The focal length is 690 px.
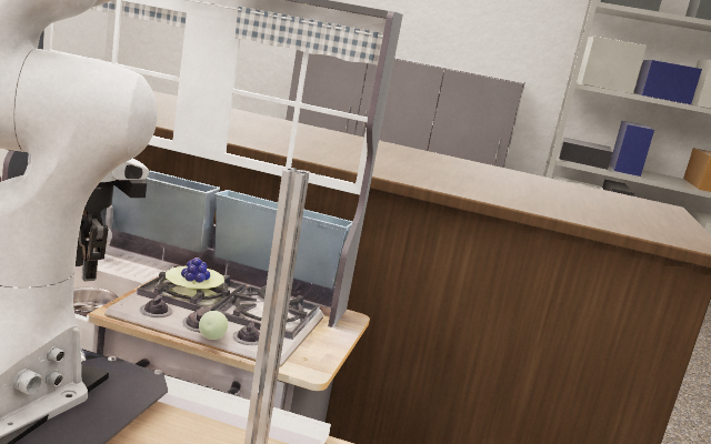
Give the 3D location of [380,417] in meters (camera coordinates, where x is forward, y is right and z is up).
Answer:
(1.432, 0.052, -0.408)

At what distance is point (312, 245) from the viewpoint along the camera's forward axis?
3.890 ft

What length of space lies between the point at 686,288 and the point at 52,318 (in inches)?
40.52

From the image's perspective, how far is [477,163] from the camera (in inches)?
66.32

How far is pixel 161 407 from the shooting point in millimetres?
854

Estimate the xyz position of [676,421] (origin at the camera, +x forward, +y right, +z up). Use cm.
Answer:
(221.8, 103.4, -64.3)

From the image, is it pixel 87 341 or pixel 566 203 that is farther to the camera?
pixel 566 203

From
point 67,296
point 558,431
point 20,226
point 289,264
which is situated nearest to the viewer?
point 289,264

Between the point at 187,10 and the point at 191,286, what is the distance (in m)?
0.480

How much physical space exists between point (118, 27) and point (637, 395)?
3.833ft

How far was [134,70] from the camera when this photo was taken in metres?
1.245

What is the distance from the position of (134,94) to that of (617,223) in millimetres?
937

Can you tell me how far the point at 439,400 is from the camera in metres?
1.389

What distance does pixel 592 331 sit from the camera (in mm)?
1279

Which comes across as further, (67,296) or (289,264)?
(67,296)

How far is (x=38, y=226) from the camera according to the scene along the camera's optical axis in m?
0.725

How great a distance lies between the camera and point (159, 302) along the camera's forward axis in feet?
3.531
